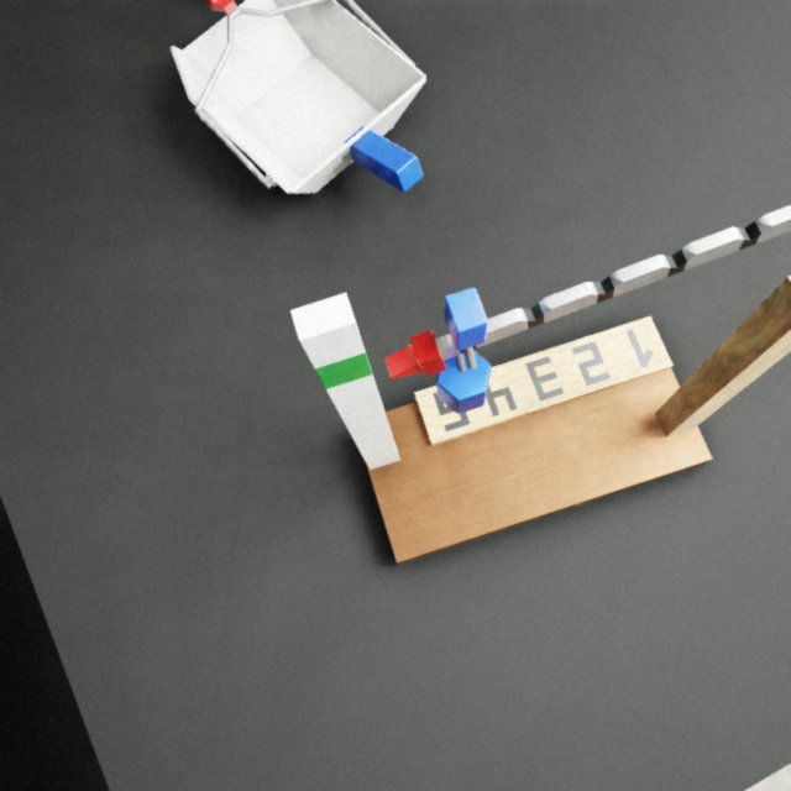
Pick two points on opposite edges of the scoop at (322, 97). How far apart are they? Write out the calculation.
True size ≈ 13.5 cm
Edge pixels: (187, 97), (414, 97)
Size in the image = 414 - 187 = 227 px
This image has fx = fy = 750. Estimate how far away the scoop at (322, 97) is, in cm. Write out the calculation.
Depth = focal length * true size / size in the image = 750 * 13.5 / 227 = 44.6 cm
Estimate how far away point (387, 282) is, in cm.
44.2
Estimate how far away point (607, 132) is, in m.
0.461
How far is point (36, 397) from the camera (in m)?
0.438
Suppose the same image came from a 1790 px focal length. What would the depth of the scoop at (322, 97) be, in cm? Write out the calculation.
Depth = focal length * true size / size in the image = 1790 * 13.5 / 227 = 106.5 cm
